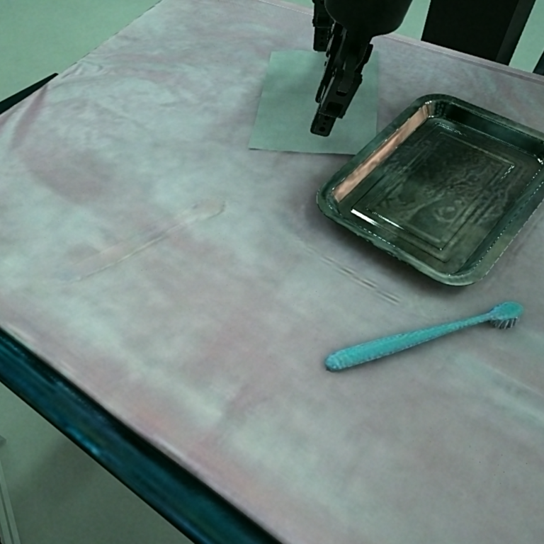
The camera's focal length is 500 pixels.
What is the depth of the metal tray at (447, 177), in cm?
56.2
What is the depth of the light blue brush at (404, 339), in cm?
44.6
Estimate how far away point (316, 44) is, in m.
0.66
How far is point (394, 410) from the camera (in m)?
0.42
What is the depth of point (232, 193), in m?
0.57
